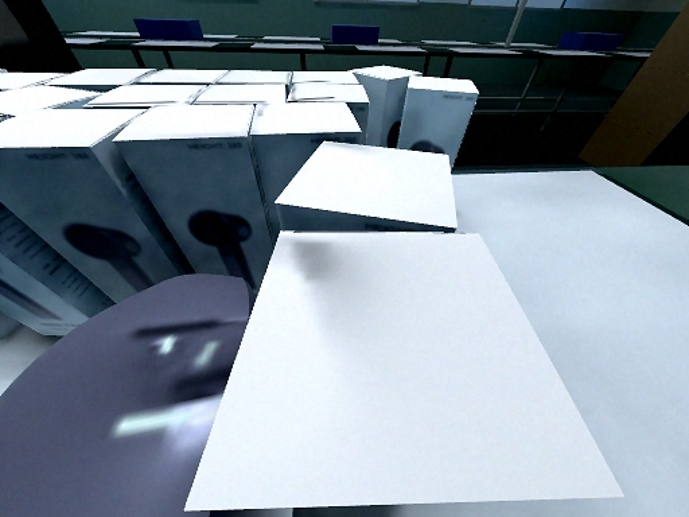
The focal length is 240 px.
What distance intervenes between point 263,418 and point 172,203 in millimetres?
173

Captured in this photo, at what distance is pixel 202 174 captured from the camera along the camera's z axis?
0.515 feet

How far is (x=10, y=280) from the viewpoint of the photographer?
17.8 cm

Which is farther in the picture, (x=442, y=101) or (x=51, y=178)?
(x=442, y=101)

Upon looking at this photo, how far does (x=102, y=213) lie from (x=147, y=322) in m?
0.11

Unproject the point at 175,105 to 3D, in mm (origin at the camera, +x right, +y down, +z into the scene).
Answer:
(-126, -114, 180)

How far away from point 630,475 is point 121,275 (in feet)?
1.38

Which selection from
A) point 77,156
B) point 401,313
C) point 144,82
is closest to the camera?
point 401,313

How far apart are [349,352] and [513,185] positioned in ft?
1.85

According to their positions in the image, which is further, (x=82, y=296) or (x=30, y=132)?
(x=82, y=296)

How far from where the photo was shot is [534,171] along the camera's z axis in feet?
1.72

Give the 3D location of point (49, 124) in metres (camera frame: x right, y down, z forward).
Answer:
(-0.180, -0.082, 0.148)

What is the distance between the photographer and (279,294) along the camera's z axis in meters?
0.07

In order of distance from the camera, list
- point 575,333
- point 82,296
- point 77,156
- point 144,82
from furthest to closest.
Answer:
point 575,333 > point 144,82 > point 82,296 > point 77,156

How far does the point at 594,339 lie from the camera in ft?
0.83

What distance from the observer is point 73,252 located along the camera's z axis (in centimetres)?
17.7

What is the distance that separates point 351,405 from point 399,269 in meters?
0.04

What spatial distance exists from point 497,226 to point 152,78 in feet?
1.56

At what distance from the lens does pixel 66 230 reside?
164mm

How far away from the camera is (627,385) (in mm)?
222

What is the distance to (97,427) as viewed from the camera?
67mm

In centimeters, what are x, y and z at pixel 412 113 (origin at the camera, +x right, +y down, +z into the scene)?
(7.5, -15.9, 26.6)

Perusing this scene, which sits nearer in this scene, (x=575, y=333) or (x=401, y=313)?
(x=401, y=313)
